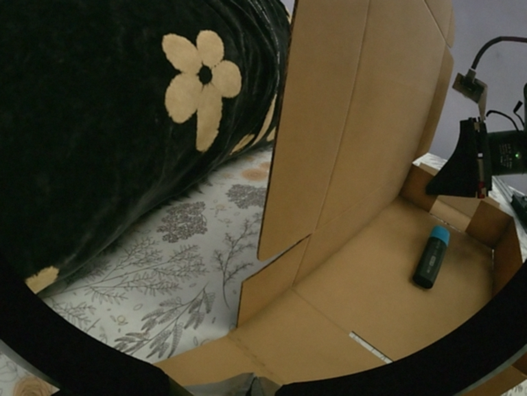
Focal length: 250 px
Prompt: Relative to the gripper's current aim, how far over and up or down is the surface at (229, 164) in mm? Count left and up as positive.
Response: [+50, +88]

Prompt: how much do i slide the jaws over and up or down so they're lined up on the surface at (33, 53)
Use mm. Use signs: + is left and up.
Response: [+135, +151]

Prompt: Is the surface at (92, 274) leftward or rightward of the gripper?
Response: left

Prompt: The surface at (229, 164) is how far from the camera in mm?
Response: 380

